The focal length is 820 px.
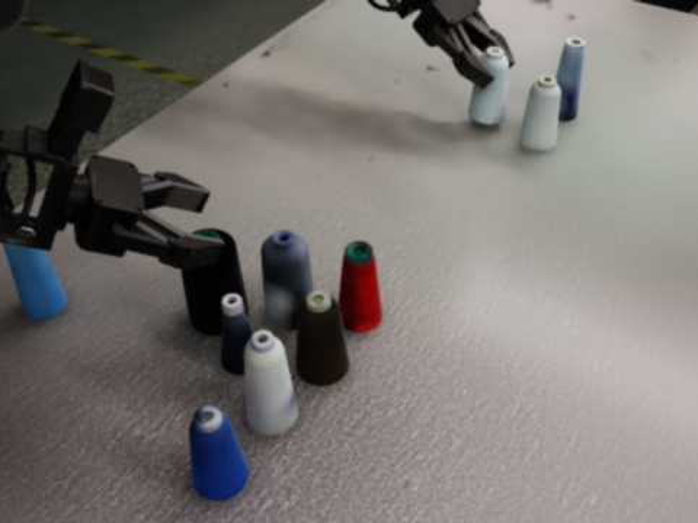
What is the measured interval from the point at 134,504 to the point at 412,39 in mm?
893

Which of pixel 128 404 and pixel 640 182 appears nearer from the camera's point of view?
pixel 128 404

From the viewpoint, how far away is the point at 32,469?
30.36 inches

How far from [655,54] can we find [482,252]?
1.894ft

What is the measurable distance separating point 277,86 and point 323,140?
16.0cm

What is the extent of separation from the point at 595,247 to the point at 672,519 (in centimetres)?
35.9

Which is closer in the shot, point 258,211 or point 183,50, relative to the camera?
point 258,211

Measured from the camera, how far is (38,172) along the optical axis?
91.59 inches

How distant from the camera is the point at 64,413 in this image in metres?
0.817

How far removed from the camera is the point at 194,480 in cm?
73.8

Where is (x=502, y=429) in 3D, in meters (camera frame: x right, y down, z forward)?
(0.149, 0.164, 0.789)

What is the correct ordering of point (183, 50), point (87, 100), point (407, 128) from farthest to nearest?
point (183, 50) → point (407, 128) → point (87, 100)

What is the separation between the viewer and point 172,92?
262.0 centimetres

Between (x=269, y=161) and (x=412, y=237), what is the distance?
0.791ft

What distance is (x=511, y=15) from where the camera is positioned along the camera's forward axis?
4.625 feet

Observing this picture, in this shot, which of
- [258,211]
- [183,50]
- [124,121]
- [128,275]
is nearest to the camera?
[128,275]

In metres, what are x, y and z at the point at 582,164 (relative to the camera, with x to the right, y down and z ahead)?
(0.317, -0.131, 1.095)

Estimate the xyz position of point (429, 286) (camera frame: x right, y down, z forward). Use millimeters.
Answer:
(92, 29, 932)

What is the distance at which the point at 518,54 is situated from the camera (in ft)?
4.303

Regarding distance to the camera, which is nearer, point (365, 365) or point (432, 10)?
point (365, 365)

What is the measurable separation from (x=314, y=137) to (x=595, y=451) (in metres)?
0.593

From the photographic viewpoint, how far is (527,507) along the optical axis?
72.8 centimetres

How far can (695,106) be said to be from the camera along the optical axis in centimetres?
119.5
